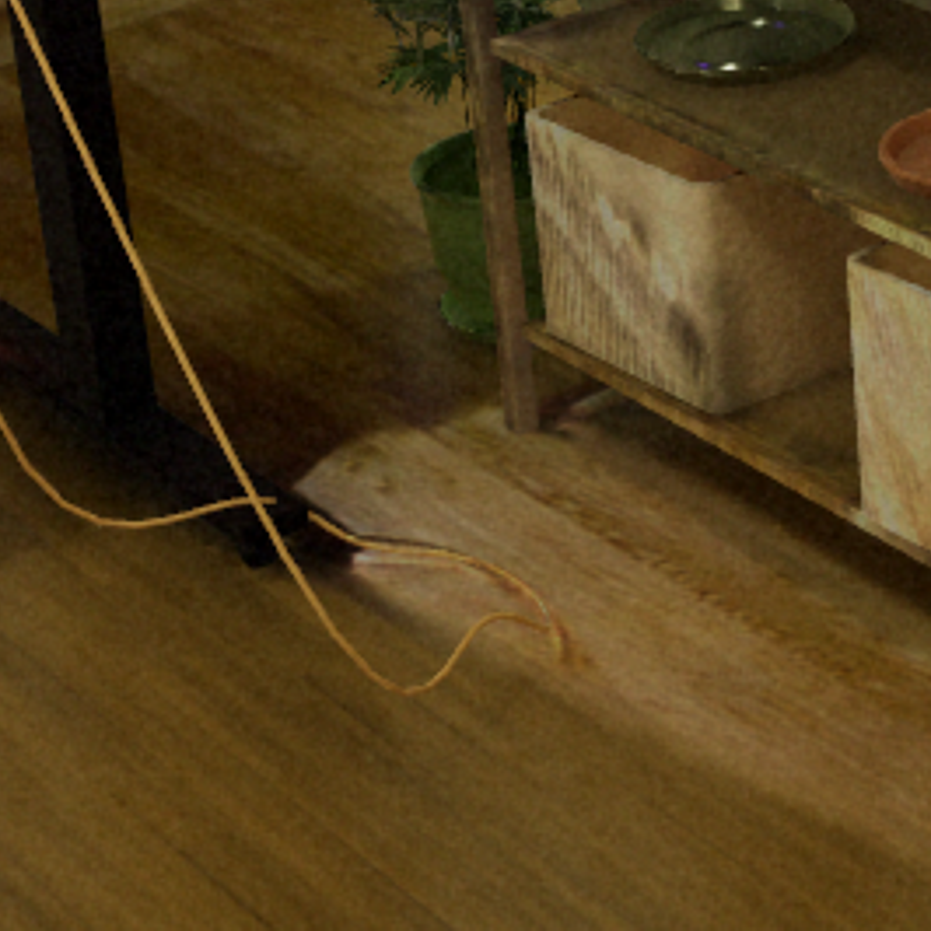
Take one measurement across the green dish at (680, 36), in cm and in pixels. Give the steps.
Physical span ≈ 20.9 cm
Edges: (633, 38), (854, 38)
Span in the image = 854 − 633 = 221 px
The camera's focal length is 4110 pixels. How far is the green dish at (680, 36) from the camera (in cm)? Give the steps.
Depth = focal length × physical span / span in the image = 4110 × 20.9 / 221 = 388.7 cm
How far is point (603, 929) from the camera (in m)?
3.271
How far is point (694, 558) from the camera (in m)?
3.808
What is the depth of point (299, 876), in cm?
339.9
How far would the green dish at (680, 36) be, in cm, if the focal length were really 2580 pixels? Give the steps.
Depth = focal length × physical span / span in the image = 2580 × 20.9 / 221 = 244.0 cm
